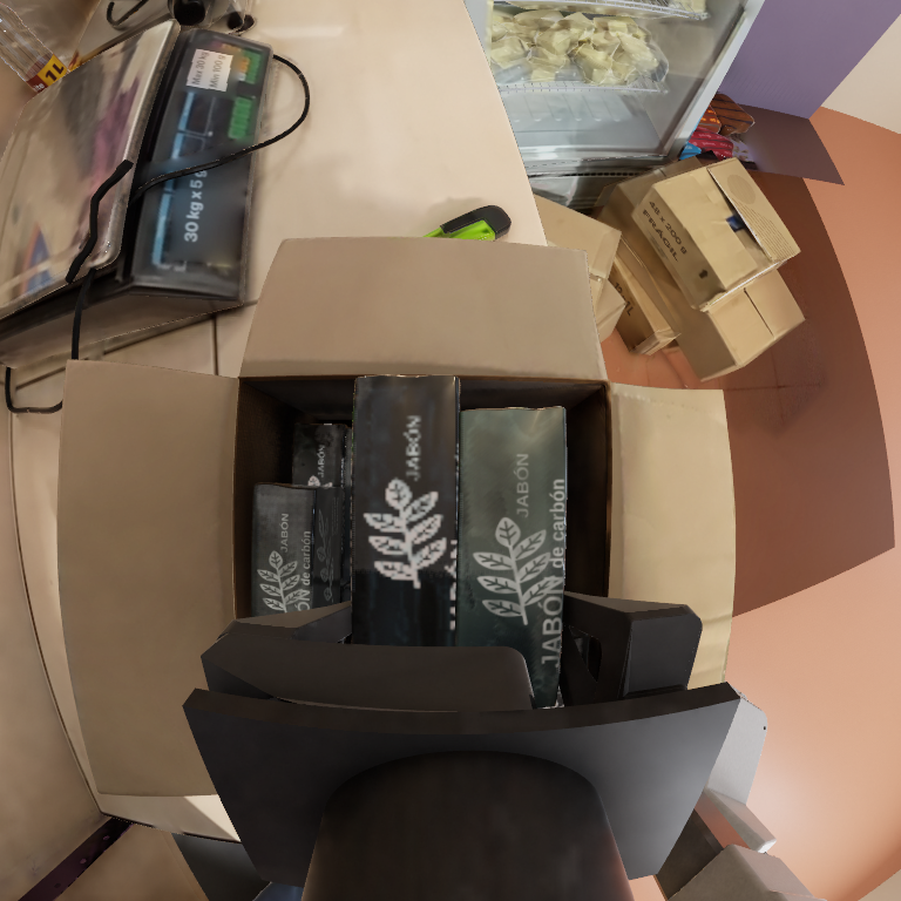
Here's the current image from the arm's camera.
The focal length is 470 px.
fingertips to the point at x=716, y=573 along approach axis: 2.2 in
the point at x=79, y=523 L-R distance from jaws: 7.1 in to the left
claw tip to the point at x=502, y=265 distance: 7.1 in
the point at x=716, y=573 lateral position vs fingertips: 5.8 in to the right
